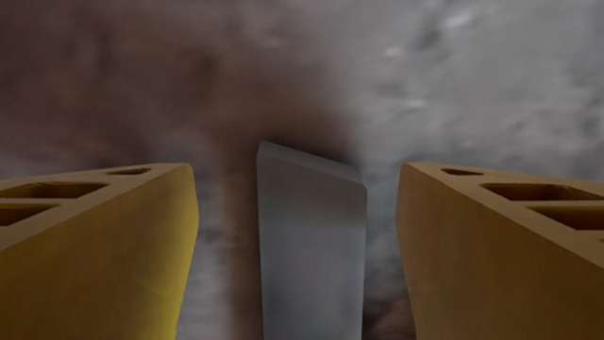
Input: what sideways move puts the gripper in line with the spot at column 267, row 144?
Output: left: 5 mm
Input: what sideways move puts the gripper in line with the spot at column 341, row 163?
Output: right: 9 mm
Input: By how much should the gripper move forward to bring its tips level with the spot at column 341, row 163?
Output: 7 mm
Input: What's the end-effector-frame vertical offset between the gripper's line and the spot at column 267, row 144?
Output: up: 6 mm
